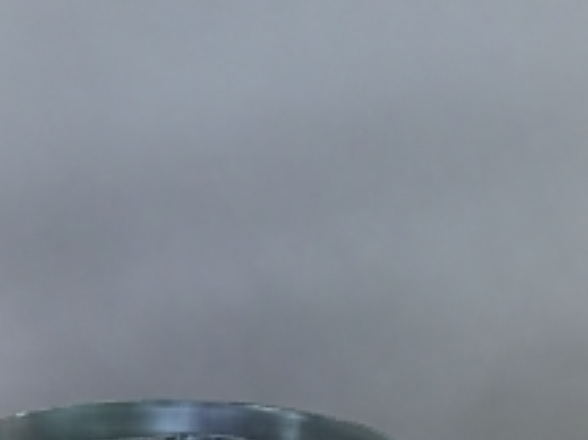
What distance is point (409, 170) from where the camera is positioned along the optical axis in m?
0.303

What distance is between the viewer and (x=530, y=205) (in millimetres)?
306

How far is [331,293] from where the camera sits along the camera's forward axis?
0.988ft

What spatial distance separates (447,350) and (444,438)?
2.4 cm

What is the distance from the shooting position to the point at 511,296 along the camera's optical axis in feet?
1.000

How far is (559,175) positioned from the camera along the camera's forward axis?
30.6 centimetres

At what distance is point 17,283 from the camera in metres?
0.294

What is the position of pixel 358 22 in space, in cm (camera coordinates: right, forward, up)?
(1.6, 30.3, 5.2)

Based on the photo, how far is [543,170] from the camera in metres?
0.306

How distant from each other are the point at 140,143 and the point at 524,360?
117 millimetres

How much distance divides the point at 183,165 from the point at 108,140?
2.1 cm

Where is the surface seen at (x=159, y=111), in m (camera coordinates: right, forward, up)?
(-0.036, 0.298, 0.029)

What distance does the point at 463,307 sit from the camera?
30.4 centimetres

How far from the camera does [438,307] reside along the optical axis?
30.3 cm

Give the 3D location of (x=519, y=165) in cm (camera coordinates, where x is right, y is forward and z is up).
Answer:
(5.8, 30.5, 1.4)
